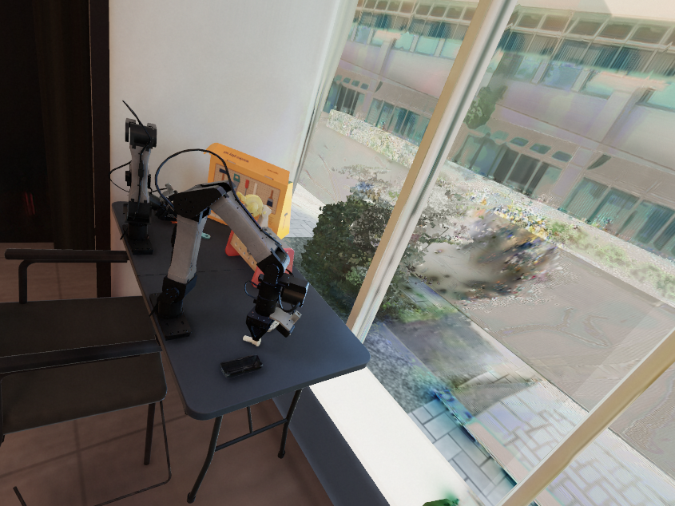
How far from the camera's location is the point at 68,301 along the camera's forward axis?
131.4cm

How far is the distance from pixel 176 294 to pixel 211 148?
892mm

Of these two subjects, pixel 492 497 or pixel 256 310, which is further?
pixel 492 497

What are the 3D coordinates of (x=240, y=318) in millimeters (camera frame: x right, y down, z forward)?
(-326, 217, 1111)

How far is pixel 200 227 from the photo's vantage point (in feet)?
2.873

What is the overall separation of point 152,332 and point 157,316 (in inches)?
16.13

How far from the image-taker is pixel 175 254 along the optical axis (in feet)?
2.933

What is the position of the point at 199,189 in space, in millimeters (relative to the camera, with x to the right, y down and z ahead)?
(-322, -145, 797)

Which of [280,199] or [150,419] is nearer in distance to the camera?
[150,419]

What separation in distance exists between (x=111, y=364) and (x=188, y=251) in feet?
1.924

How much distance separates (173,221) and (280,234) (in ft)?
1.560

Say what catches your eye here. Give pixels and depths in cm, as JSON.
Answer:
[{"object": "black case", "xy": [230, 368], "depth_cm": 91.2}, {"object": "chair", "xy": [41, 374], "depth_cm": 102.9}]

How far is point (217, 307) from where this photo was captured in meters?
1.122

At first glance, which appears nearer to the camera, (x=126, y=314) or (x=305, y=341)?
(x=305, y=341)

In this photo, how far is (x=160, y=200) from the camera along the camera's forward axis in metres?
1.451

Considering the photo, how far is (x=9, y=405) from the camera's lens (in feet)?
3.042

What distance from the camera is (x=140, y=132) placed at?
1.162m

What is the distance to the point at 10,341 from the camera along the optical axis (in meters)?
1.094
